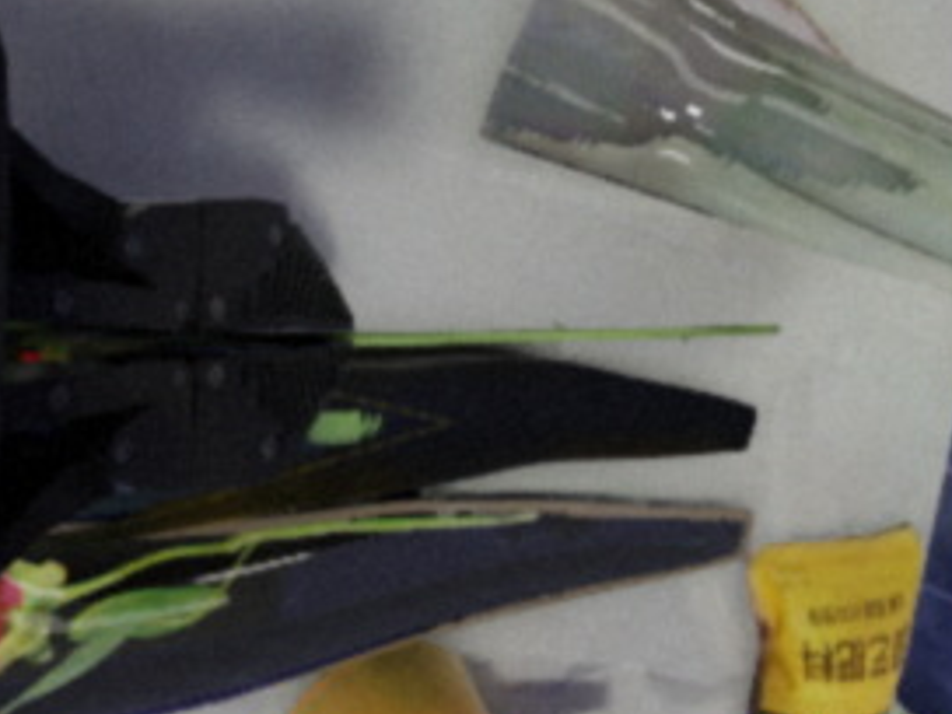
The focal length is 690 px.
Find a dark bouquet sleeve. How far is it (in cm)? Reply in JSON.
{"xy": [201, 600], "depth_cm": 25.0}
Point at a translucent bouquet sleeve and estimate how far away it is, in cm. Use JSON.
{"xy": [768, 134], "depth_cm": 30.7}
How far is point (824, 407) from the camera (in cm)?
46.3
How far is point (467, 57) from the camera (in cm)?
32.1
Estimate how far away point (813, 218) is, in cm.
31.4
